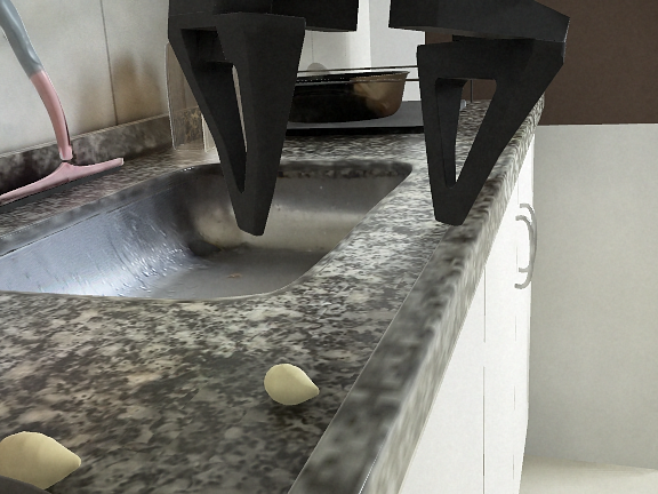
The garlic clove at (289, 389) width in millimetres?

23 millimeters

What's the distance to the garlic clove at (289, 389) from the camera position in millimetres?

372 millimeters

